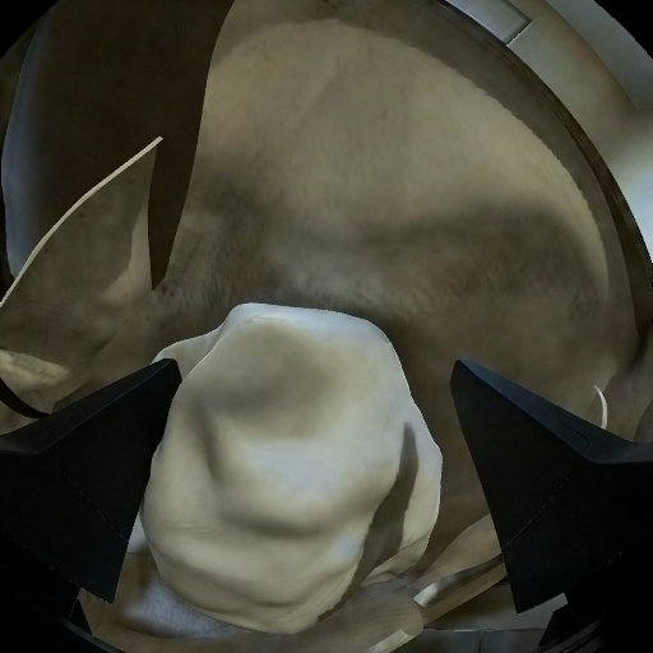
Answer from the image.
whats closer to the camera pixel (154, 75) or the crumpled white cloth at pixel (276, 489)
crumpled white cloth at pixel (276, 489)
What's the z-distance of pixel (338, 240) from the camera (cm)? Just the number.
8.2
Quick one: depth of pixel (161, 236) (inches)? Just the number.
6.1
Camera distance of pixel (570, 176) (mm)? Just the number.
70
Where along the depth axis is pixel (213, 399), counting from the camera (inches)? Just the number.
2.4
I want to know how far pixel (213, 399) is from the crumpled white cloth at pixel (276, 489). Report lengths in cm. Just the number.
2.5
